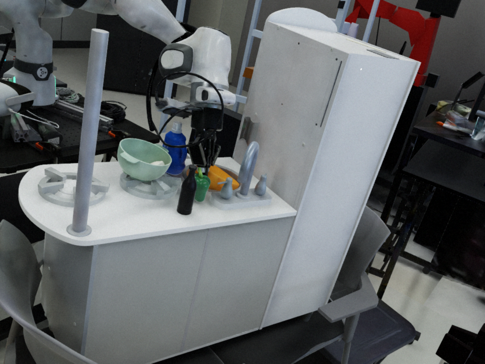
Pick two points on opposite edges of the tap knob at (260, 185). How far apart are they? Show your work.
Actual size ≈ 4.8 cm
Endpoints: (260, 195), (261, 175)
Size in the image = sqrt((261 - 260)^2 + (195 - 175)^2) = 20 px
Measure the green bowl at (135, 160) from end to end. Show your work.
Actual size ≈ 11.1 cm
Endpoints: (117, 153), (168, 168)
Size in the image = sqrt((168 - 117)^2 + (168 - 153)^2) = 53 px
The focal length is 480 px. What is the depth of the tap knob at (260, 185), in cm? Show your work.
Depth = focal length * actual size / size in the image = 480 * 4.8 / 20 = 115.2 cm
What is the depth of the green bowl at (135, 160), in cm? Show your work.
Depth = focal length * actual size / size in the image = 480 * 11.1 / 53 = 100.5 cm
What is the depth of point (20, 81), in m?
1.575
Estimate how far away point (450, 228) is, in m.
2.638
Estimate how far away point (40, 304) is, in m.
1.791
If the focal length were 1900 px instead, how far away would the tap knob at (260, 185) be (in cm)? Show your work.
Depth = focal length * actual size / size in the image = 1900 * 4.8 / 20 = 456.0 cm
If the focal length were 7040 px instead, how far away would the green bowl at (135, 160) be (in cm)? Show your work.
Depth = focal length * actual size / size in the image = 7040 * 11.1 / 53 = 1474.4 cm
